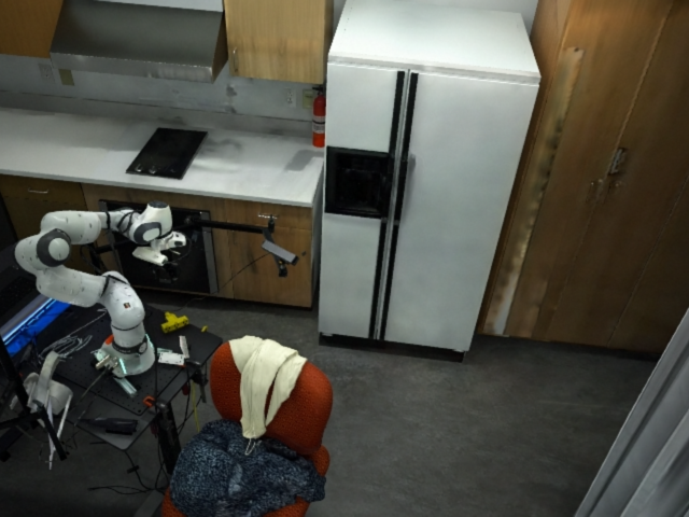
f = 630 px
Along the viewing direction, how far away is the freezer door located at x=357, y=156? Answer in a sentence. The estimated depth of the freezer door located at x=357, y=156 from the camera is 2.74 meters.
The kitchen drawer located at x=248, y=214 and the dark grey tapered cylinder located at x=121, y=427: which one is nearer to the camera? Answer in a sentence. Between the dark grey tapered cylinder located at x=121, y=427 and the kitchen drawer located at x=248, y=214, the nearer to the camera turns out to be the dark grey tapered cylinder.
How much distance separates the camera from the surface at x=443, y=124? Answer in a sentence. The distance from the camera to the surface at x=443, y=124 comes out to 2.60 meters.
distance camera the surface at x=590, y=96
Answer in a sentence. The camera depth at the surface at x=590, y=96 is 2.62 meters.
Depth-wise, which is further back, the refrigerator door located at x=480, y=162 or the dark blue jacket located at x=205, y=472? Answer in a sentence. Seen from the camera, of the refrigerator door located at x=480, y=162 and the dark blue jacket located at x=205, y=472 the further one is the refrigerator door.
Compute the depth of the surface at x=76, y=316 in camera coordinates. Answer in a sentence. In this image, the depth of the surface at x=76, y=316 is roughly 2.65 meters.
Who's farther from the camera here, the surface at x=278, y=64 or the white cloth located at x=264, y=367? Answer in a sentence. In terms of distance to the camera, between the surface at x=278, y=64 and the white cloth located at x=264, y=367 the larger belongs to the surface at x=278, y=64.
